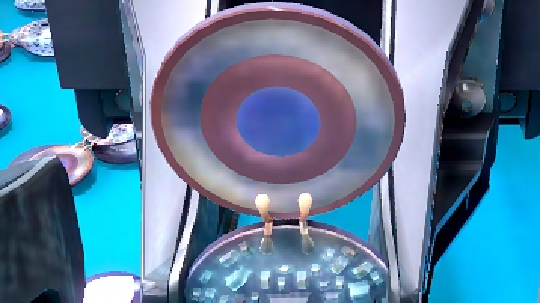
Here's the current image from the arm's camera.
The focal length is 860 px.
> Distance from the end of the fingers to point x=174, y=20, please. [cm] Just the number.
5.1
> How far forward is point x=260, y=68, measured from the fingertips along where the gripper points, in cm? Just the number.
1.0
